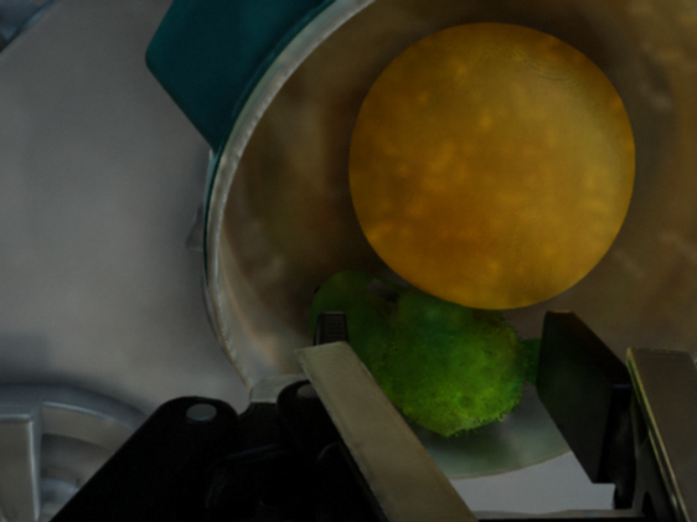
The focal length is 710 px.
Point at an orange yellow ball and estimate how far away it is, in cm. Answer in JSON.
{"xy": [546, 182], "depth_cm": 13.6}
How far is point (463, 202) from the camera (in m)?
0.14
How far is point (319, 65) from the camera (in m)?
0.18
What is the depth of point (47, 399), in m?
0.24
